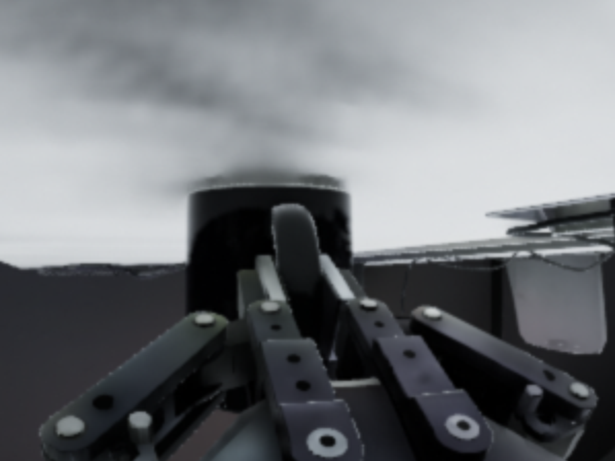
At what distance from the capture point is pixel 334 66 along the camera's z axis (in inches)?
3.75

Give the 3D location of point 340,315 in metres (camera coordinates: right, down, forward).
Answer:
(0.010, 0.025, 0.136)

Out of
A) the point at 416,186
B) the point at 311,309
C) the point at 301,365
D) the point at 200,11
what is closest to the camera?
the point at 200,11

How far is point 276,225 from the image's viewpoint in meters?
0.156

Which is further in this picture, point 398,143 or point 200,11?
point 398,143

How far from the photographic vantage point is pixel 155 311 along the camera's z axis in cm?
195.7

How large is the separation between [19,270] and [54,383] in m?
0.527

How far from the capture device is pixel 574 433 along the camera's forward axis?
0.307ft

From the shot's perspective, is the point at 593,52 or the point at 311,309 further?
the point at 311,309

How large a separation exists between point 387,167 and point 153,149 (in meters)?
0.097

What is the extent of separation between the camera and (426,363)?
0.097 meters

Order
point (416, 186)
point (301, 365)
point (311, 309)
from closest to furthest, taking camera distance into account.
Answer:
point (301, 365) → point (311, 309) → point (416, 186)

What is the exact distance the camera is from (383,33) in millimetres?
81

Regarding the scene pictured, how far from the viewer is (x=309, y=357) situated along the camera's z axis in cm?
9.5

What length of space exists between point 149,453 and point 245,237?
117 mm

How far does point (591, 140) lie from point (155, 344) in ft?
0.531

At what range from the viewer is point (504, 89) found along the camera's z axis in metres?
0.108

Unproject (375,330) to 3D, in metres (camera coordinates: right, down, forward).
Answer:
(0.018, 0.025, 0.117)

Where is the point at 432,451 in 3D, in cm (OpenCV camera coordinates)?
(2.4, 3.7, 7.2)

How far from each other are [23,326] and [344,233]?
1.914 meters

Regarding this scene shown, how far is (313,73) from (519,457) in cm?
9.0

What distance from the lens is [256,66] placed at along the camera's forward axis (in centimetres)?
9.3
